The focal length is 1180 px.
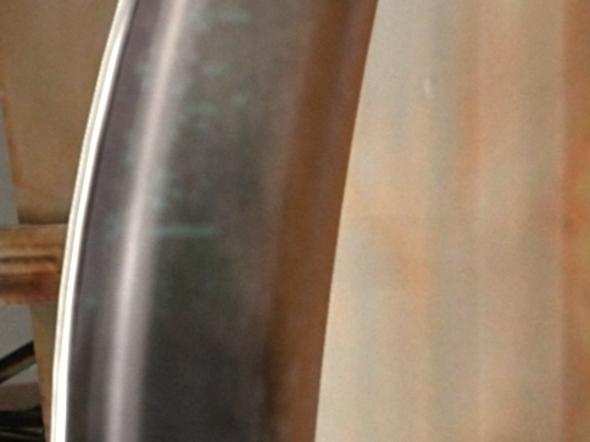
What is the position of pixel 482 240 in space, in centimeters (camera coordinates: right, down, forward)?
(4.1, 0.4, 26.8)

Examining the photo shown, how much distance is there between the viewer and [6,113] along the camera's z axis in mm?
448

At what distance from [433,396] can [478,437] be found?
0.022 m

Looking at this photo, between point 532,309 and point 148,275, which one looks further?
point 532,309

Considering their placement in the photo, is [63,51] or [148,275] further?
[63,51]

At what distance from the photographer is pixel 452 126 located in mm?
278

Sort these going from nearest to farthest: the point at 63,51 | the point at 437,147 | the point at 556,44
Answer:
1. the point at 556,44
2. the point at 437,147
3. the point at 63,51

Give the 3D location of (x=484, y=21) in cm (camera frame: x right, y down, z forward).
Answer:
(4.1, -4.4, 26.4)

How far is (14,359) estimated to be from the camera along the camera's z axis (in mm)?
1752

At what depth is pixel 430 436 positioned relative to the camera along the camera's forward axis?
0.293 meters

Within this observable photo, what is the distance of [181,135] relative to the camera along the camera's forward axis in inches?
4.45

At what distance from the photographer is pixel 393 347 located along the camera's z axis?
31.1cm

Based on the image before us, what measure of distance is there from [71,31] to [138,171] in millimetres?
336

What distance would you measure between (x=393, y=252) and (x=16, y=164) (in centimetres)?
19.6

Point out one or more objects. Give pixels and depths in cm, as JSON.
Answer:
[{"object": "silver kitchen cleaver", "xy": [218, 11], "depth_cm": 11.2}]

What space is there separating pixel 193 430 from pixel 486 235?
6.24 inches

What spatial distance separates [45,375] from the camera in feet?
1.496

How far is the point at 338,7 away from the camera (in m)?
0.114
